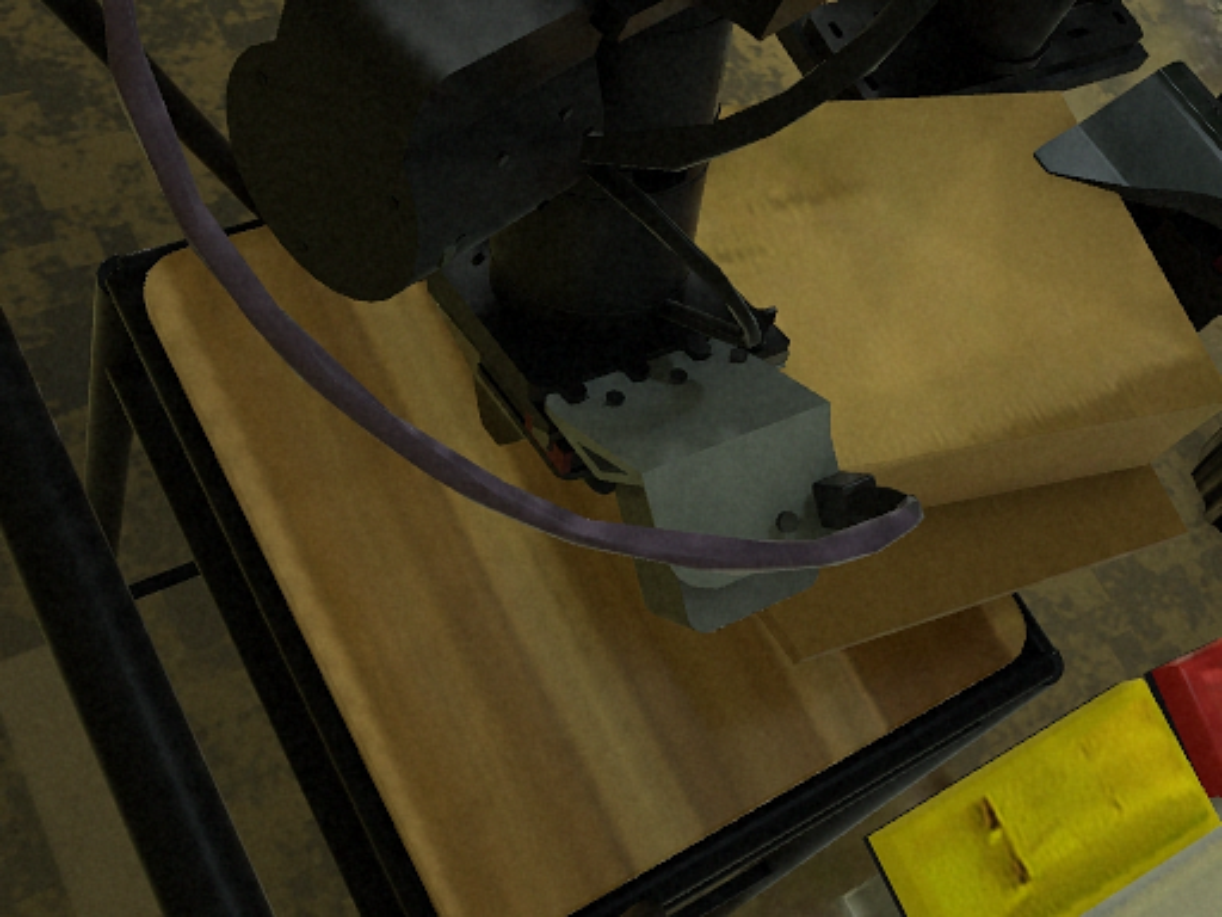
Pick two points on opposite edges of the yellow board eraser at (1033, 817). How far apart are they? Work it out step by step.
Real span ≈ 6.5 cm
Endpoints: (997, 757), (1089, 909)
Apparent span = √((1089 - 997)² + (909 - 757)²) = 178 px
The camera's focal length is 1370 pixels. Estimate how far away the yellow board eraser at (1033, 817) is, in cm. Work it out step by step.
Distance from the camera = focal length × real span / apparent span = 1370 × 6.5 / 178 = 50.0 cm
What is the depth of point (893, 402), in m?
0.521
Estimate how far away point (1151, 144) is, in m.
0.605
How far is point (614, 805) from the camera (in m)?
0.542
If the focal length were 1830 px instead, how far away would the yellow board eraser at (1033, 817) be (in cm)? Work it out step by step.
Distance from the camera = focal length × real span / apparent span = 1830 × 6.5 / 178 = 66.8 cm
